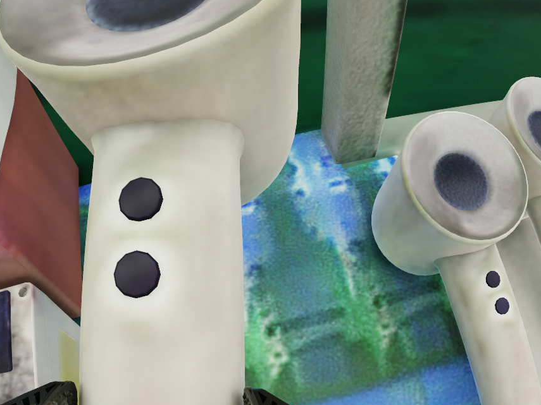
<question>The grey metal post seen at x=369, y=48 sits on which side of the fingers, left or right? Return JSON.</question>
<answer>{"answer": "right"}</answer>
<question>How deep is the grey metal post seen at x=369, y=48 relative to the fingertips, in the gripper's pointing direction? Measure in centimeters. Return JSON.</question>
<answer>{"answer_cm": 20.9}</answer>
